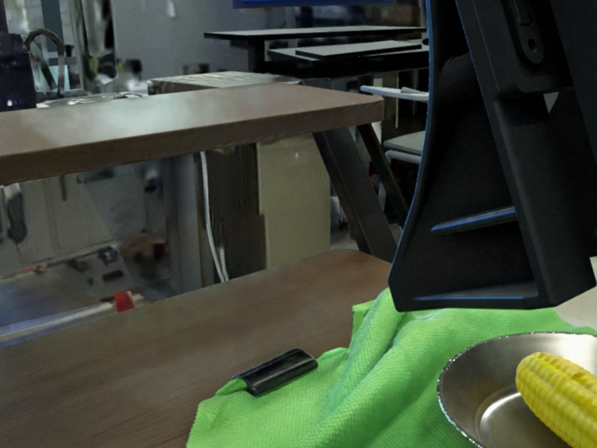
Please tell me the depth of the yellow corn at <583, 414> as seen from the camera. Give it in centimetres. A rough figure will do. Format: JSON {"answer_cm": 32}
Which is the closer of the two, the surface at <340, 96> or the surface at <198, 422>? Format: JSON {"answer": "surface at <198, 422>"}
How far would I have to move to get from the surface at <198, 422> to the yellow corn at <583, 414> in a straight line? Give it in centimetres. A rough figure will do. Format: JSON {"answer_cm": 18}
Along the optical axis, what's the offset from the surface at <443, 306> to the surface at <34, 144>? Give it in centimetres. A rough figure will do. Format: JSON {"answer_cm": 18}
